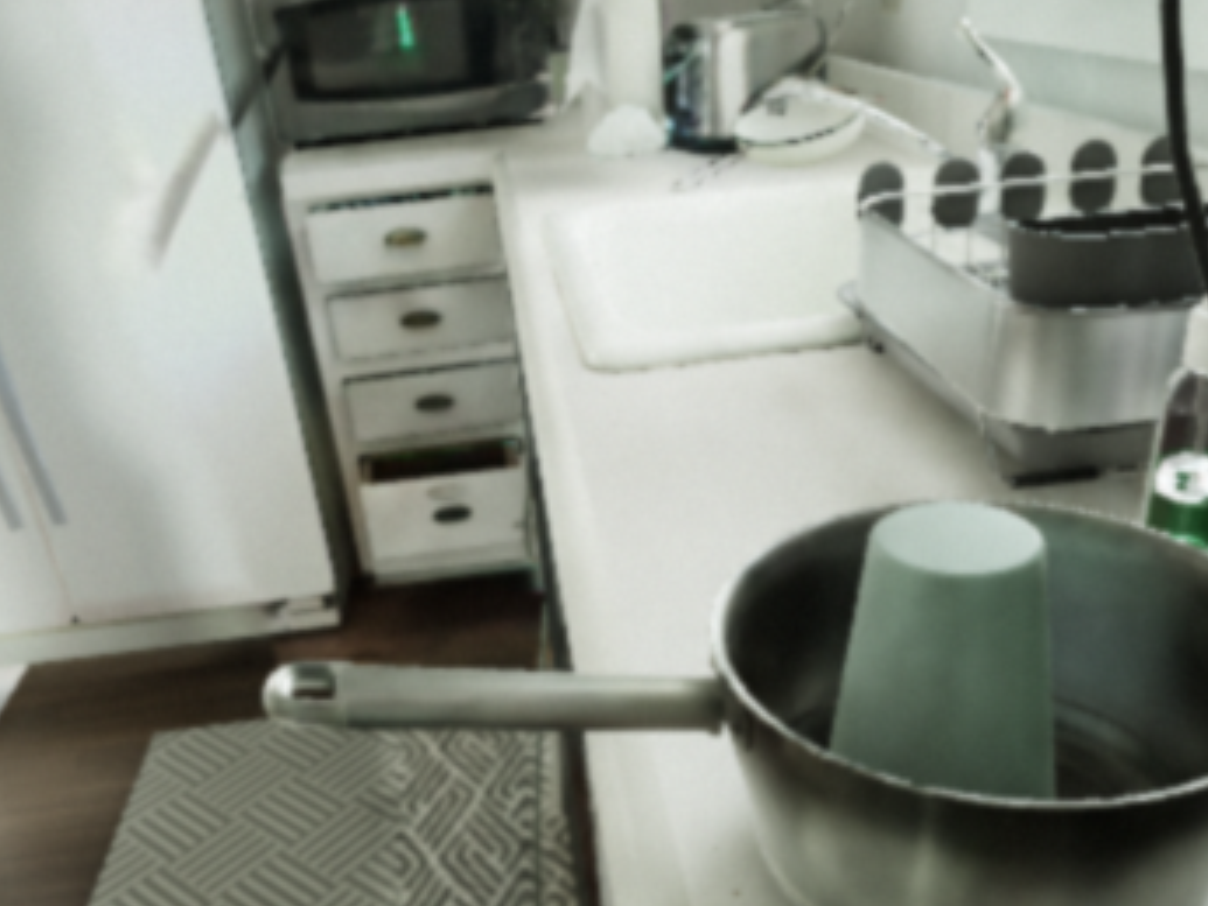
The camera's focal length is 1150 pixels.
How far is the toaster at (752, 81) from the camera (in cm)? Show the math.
Real size ≈ 26.1 cm
Edges: (662, 92), (829, 73)
Size in the image = √((829 - 662)² + (92 - 73)²) = 168 px
Distance from the camera = focal length · real size / size in the image = 1150 · 26.1 / 168 = 178.7 cm
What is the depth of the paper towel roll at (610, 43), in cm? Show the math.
Real size ≈ 14.8 cm
Edges: (570, 43), (660, 43)
Size in the image = 660 - 570 = 90 px
Distance from the camera = focal length · real size / size in the image = 1150 · 14.8 / 90 = 189.1 cm
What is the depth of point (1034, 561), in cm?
36.4
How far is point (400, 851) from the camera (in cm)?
180.3
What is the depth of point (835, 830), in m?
0.36
